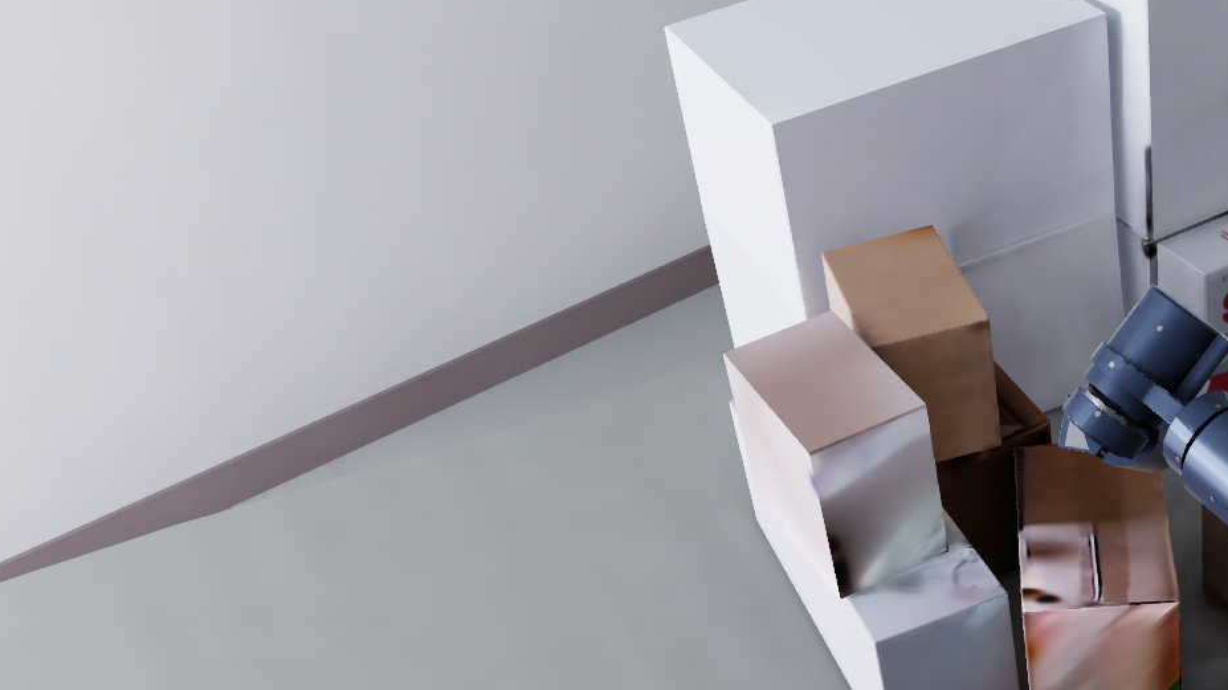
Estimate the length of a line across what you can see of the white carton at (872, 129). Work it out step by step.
True size ≈ 47.2 cm
Edge pixels: (698, 184), (1108, 56)
Size in the image = √((1108 − 698)² + (184 − 56)²) = 430 px
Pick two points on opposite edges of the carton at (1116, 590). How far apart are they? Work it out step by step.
True size ≈ 13.3 cm
Edge pixels: (1021, 595), (1178, 587)
Size in the image = √((1178 − 1021)² + (595 − 587)²) = 157 px
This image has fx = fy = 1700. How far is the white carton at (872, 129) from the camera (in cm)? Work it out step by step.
Depth = focal length × true size ÷ size in the image = 1700 × 47.2 ÷ 430 = 186.6 cm
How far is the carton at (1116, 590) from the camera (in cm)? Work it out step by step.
Depth = focal length × true size ÷ size in the image = 1700 × 13.3 ÷ 157 = 144.0 cm
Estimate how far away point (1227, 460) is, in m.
1.091
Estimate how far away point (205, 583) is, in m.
1.915
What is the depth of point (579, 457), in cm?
200.2
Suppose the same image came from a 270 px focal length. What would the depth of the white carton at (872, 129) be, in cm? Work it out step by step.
Depth = focal length × true size ÷ size in the image = 270 × 47.2 ÷ 430 = 29.6 cm
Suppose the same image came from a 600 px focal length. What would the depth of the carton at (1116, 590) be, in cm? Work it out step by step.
Depth = focal length × true size ÷ size in the image = 600 × 13.3 ÷ 157 = 50.8 cm
